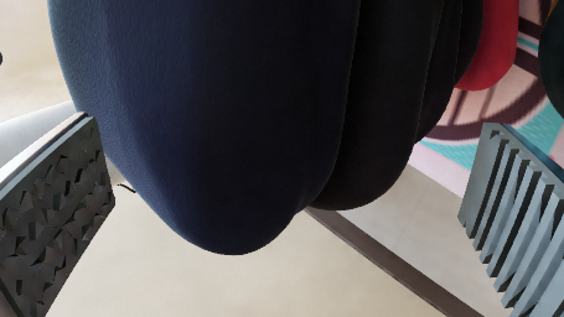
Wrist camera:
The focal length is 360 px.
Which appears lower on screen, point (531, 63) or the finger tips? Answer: the finger tips
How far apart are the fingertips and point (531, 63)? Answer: ~7.2 in
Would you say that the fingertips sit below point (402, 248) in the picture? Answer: no
